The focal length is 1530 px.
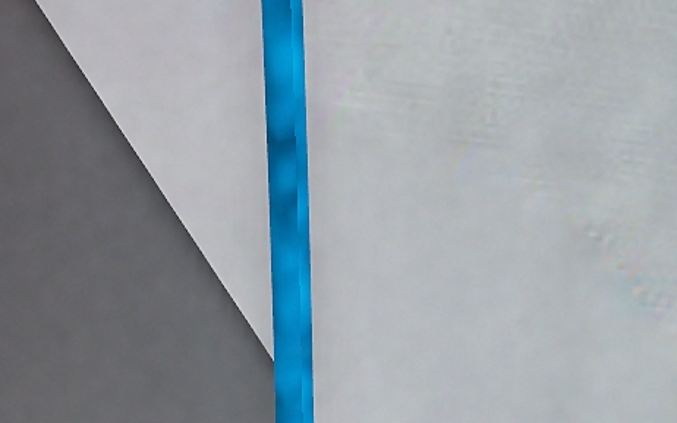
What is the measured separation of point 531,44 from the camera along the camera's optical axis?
148 mm

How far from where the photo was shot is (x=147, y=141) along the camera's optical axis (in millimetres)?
148

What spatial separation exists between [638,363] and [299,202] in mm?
68

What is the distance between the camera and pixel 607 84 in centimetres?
15.0

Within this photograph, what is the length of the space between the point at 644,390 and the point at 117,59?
63mm

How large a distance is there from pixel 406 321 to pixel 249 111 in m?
0.026

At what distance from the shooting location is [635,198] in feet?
0.500

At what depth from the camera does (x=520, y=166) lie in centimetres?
15.1

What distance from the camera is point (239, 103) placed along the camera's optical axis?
148 mm

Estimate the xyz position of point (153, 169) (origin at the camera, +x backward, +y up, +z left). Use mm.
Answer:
(-149, 4, 18)

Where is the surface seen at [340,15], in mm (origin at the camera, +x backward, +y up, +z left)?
(-147, 19, 0)

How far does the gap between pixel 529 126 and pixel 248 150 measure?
27 mm

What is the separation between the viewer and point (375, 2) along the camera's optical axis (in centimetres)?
14.7

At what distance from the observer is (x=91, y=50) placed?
0.478 ft
